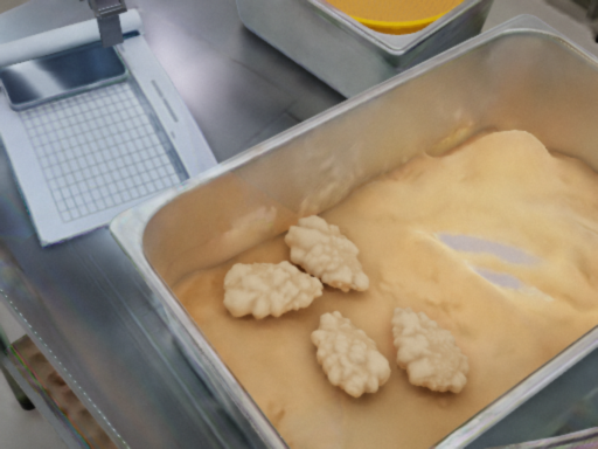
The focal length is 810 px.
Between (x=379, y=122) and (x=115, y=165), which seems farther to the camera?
(x=115, y=165)

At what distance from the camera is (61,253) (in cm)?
83.9

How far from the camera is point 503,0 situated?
2554 mm

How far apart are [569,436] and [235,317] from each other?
1.019 ft

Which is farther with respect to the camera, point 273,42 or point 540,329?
point 273,42

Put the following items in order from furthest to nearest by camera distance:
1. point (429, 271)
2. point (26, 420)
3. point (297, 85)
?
point (26, 420), point (297, 85), point (429, 271)

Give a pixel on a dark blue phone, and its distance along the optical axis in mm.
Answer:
(67,80), 968 mm

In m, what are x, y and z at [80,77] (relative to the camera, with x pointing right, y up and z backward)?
(-0.264, 0.176, -0.971)

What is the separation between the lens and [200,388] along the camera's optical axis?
75.0 centimetres

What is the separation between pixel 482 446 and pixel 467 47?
400 millimetres

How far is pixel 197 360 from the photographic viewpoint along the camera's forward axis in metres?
0.72

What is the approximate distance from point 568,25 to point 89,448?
6.316 feet

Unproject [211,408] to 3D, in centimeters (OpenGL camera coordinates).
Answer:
(-8.0, -16.8, -73.8)

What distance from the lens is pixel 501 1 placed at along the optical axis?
8.365 ft

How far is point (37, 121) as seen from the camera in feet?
3.08

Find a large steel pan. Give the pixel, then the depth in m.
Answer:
(367, 142), 0.829 m

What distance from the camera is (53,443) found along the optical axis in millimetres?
1599

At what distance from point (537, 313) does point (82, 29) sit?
650 millimetres

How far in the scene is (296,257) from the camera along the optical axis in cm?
78.3
